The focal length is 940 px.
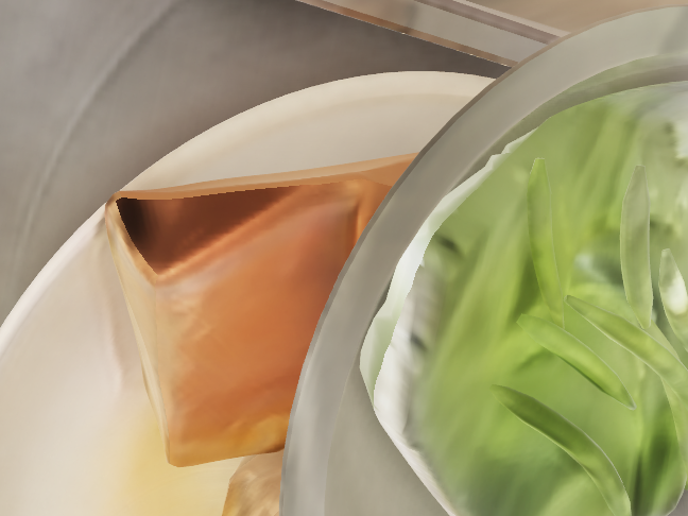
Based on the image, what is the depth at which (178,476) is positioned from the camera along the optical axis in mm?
296

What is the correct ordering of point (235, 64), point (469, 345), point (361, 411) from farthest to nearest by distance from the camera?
1. point (235, 64)
2. point (361, 411)
3. point (469, 345)

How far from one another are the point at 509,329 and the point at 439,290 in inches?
0.88

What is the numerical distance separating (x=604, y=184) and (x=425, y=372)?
6.7cm

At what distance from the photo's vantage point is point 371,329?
0.704ft

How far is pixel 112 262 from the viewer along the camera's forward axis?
236 millimetres

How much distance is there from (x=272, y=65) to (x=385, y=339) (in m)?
0.115

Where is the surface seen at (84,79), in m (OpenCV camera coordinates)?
(-0.073, -0.050, 0.263)

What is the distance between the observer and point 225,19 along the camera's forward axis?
0.276m

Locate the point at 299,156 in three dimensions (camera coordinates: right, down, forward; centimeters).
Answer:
(-1.2, -2.7, 25.6)

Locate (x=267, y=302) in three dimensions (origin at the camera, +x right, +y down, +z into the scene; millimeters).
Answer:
(-18, 10, 221)

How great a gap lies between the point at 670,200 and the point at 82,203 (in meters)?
0.160

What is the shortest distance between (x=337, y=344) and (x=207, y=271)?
2.16 inches

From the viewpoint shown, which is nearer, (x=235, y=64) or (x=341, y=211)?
(x=341, y=211)

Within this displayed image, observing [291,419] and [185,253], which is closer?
[291,419]

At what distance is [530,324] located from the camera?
8.33 inches

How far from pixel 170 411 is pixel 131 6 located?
0.114 meters

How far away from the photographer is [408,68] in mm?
304

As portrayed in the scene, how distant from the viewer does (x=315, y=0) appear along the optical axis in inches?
8.81

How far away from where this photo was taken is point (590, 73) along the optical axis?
0.173 metres

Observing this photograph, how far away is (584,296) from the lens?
22.4cm

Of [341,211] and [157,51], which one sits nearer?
[341,211]

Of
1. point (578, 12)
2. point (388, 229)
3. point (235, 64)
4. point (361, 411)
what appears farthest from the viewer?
point (235, 64)
